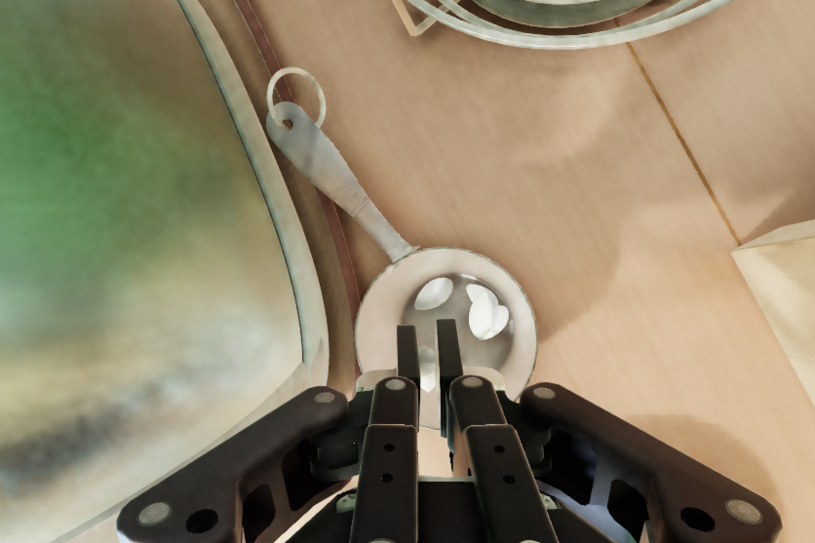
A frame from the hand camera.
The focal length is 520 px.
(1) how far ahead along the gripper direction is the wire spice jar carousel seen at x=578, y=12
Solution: 6.9 cm
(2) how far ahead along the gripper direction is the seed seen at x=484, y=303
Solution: 3.5 cm
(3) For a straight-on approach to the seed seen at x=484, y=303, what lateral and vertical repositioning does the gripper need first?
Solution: right: 2.6 cm, up: 0.3 cm
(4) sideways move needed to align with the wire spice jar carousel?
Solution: right: 6.0 cm
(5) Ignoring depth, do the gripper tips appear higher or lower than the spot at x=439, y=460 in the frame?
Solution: higher
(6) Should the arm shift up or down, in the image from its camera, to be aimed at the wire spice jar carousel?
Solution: up
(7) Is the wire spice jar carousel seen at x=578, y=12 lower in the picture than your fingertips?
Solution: no
